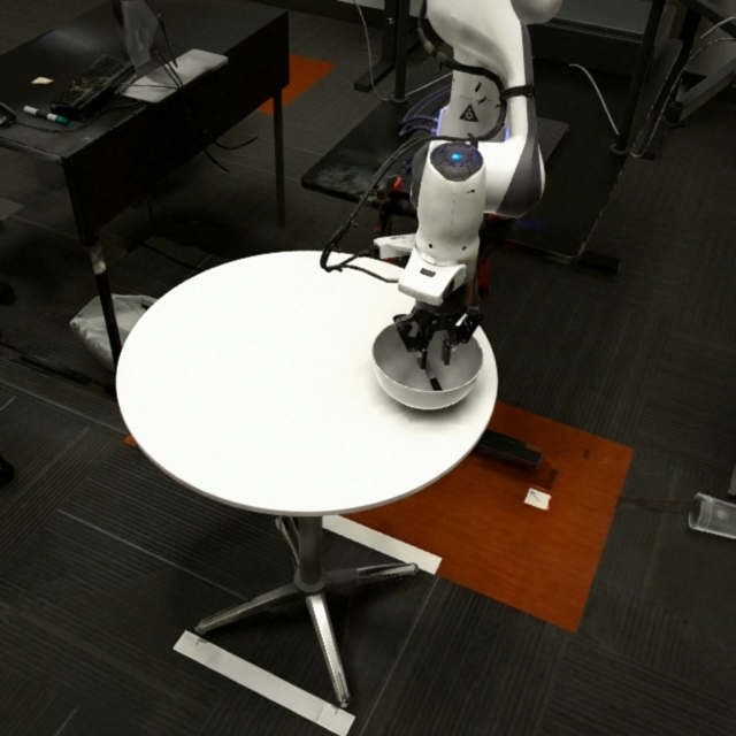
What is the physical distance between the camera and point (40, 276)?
8.662ft

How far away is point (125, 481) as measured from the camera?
2043 mm

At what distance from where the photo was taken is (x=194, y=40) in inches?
86.98

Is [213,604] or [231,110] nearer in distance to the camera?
[213,604]

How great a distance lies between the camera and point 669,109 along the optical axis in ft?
3.504

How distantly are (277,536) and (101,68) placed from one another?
1205mm

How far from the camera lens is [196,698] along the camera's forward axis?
164.6cm

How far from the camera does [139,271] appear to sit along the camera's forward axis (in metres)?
2.678

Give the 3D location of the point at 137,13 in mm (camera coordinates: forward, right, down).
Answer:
(2005, -567, -872)

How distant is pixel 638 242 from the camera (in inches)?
114.80

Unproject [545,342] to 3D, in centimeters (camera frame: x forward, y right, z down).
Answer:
(249.5, 54.3, -7.9)

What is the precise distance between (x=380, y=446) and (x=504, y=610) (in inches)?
32.01

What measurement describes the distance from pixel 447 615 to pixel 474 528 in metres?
0.249

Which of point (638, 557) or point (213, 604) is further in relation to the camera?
point (638, 557)

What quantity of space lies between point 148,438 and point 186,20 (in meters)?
1.587

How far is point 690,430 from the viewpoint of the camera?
7.360 ft

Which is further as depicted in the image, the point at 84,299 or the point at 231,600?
the point at 84,299
